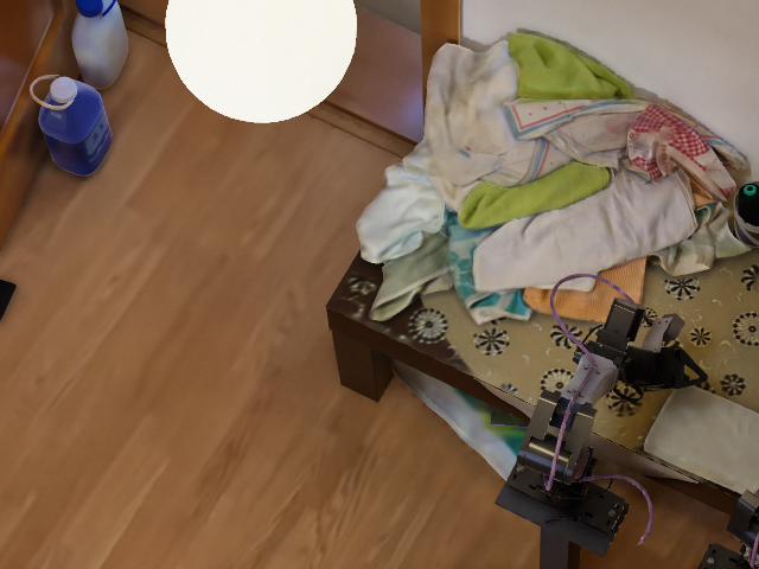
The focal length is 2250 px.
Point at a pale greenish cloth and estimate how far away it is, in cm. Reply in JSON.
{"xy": [677, 257], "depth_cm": 406.2}
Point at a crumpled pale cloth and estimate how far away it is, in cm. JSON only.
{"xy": [401, 212], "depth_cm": 408.8}
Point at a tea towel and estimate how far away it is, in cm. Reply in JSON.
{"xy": [578, 136], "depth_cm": 398.4}
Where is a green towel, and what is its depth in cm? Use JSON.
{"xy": [524, 203], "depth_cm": 396.1}
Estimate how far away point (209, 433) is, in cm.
446.0
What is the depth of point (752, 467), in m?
3.871
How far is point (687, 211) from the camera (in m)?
4.052
